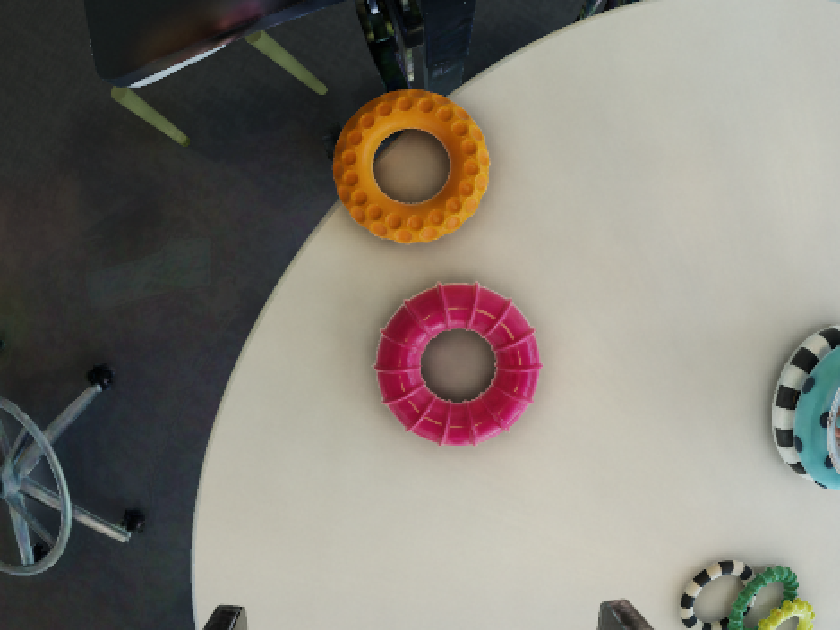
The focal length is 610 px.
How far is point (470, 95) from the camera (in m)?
0.347
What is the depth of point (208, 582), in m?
0.384
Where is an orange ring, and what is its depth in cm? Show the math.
Location: (454, 135)
Opposite edges: (333, 166), (488, 166)
Size in pixels = 488 - 333 = 155 px
Actual size ≈ 8.7 cm
Depth = focal length · actual size / size in pixels = 610 · 8.7 / 155 = 34.2 cm
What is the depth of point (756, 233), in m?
0.336
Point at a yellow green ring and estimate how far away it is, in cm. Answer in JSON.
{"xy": [806, 618], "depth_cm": 33.2}
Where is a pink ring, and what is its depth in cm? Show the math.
Location: (389, 369)
Opposite edges: (374, 369), (540, 361)
Size in pixels = √((540 - 374)² + (369 - 361)²) = 166 px
Actual size ≈ 9.3 cm
Depth = focal length · actual size / size in pixels = 610 · 9.3 / 166 = 34.2 cm
